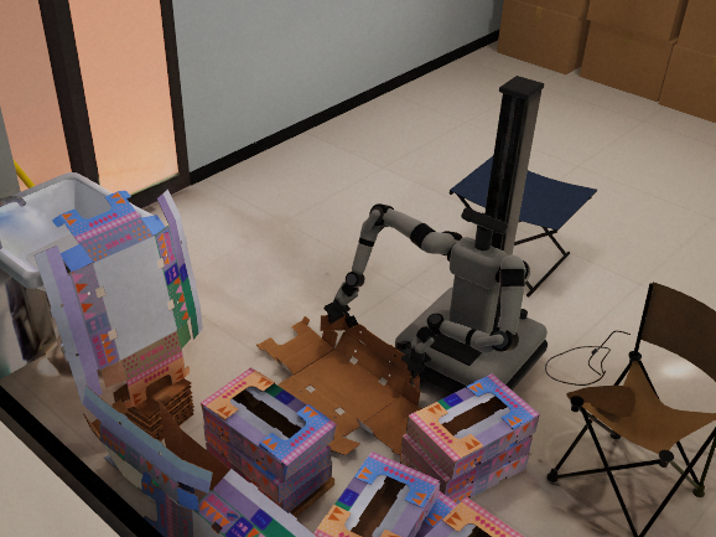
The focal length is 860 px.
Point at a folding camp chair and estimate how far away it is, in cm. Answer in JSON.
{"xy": [649, 424], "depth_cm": 296.3}
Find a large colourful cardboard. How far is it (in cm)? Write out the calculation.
Position in the image: (129, 256)
Opposite edges: (101, 214), (151, 383)
Size in pixels = sqrt((151 - 101)^2 + (383 - 214)^2) = 176 px
Physical size: about 65.6 cm
Distance = focal length * physical size / size in pixels = 860 * 65.6 / 176 = 320.5 cm
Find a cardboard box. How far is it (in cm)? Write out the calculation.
Position in the image: (447, 437)
Opposite edges: (455, 391), (491, 457)
Size in pixels = sqrt((491 - 455)^2 + (457 - 391)^2) = 75 px
Physical size: about 27.0 cm
Distance = focal length * physical size / size in pixels = 860 * 27.0 / 75 = 309.6 cm
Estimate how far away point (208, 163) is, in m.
4.82
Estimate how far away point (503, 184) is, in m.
3.13
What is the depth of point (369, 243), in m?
3.42
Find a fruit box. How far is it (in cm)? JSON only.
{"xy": [451, 488], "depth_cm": 294.1}
